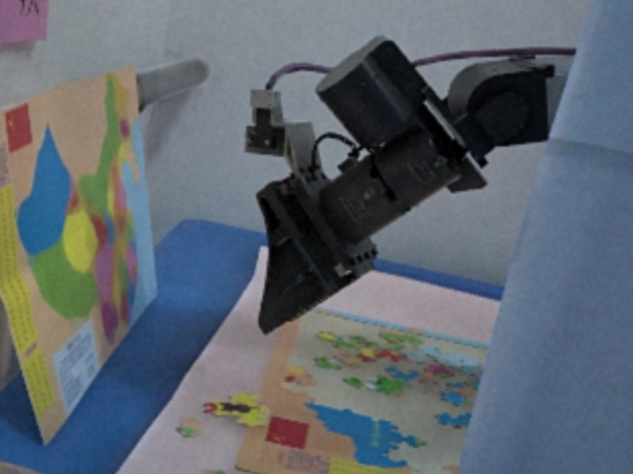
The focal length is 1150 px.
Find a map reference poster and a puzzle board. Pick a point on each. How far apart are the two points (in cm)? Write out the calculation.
Map reference poster: pixel (86, 232), depth ≈ 104.5 cm
Puzzle board: pixel (316, 436), depth ≈ 99.2 cm
Offset in the image plane ≈ 27.1 cm
Depth offset = 104.5 - 99.2 = 5.3 cm
Straight-line distance = √(offset in the image plane² + depth offset²) = √(27.1² + 5.3²) = 27.6 cm
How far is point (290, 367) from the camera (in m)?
1.13
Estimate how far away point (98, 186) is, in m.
1.09
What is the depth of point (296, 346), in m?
1.20
